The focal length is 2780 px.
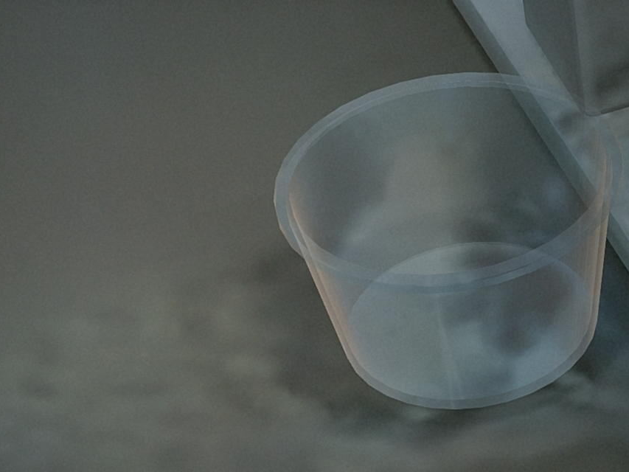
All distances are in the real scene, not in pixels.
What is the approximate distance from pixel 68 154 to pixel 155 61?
0.243 ft

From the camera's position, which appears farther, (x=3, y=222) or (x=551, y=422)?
(x=3, y=222)

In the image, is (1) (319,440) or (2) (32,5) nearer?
(1) (319,440)

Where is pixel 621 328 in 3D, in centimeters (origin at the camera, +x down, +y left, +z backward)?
(3.6, -11.9, -107.6)

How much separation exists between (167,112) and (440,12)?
0.135 metres

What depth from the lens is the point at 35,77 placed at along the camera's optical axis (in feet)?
4.189

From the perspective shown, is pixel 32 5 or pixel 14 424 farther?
pixel 32 5

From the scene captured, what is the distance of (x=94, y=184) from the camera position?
1.203 meters

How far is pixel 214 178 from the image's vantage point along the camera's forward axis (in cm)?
119.4

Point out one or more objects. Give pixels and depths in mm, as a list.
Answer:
- clear tub (506, 279): 997 mm

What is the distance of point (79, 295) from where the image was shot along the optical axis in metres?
1.144

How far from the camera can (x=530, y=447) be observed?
1030 mm

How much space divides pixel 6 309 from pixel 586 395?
25.0cm

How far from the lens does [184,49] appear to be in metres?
1.276

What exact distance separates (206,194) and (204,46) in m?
0.114

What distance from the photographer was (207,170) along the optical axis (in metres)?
1.199

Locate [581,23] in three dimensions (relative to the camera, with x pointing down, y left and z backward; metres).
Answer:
(-0.084, -0.106, -1.103)

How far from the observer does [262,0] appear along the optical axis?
1.299 metres
